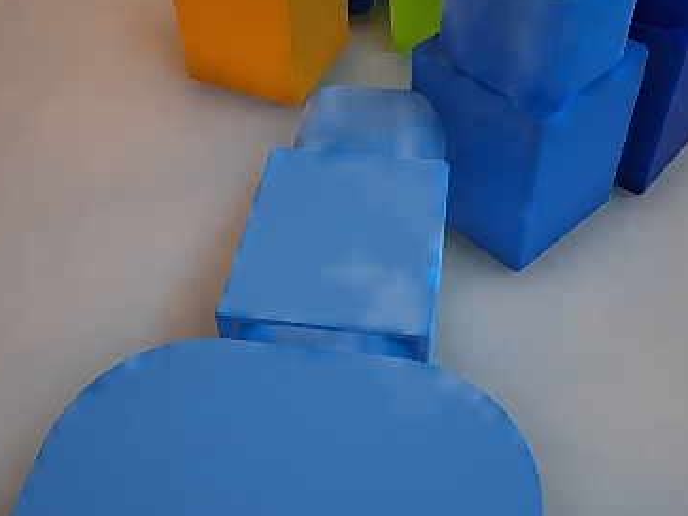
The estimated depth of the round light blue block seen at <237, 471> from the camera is 10.2 cm.
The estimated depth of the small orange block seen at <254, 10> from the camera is 18.6 cm.
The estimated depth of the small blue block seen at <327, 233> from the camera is 12.9 cm.
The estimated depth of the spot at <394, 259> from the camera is 12.5 cm.
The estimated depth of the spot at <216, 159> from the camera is 19.0 cm.
